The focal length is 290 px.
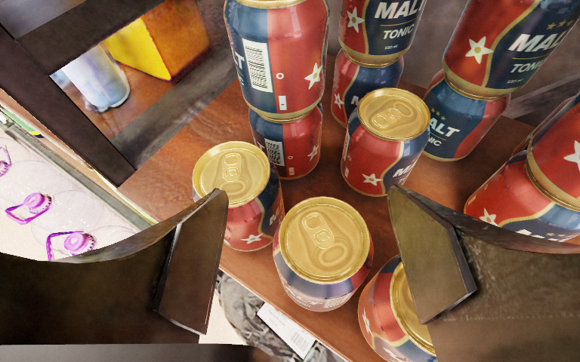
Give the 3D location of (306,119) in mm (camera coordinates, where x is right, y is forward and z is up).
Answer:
(14, 228, 49)

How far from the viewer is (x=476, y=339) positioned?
0.273 ft

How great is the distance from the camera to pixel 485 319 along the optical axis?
7.8 centimetres

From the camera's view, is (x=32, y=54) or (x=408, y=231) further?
(x=32, y=54)

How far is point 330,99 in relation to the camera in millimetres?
357

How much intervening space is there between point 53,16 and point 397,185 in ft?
0.826

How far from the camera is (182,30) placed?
36.4cm

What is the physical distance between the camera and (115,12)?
0.225 meters

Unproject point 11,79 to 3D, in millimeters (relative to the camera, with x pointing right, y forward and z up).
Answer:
(-188, 192, 68)

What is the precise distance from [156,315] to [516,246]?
100 mm

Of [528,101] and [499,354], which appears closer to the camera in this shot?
[499,354]

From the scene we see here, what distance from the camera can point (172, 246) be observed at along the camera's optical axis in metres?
0.096

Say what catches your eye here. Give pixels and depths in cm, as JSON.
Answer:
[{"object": "red blue can", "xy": [390, 127], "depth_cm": 21.6}]

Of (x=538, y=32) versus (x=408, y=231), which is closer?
(x=408, y=231)

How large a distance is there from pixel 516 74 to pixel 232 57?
0.332m

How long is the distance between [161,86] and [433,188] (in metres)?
0.363

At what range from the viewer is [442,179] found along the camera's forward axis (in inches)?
11.44

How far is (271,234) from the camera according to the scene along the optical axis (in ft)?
0.780
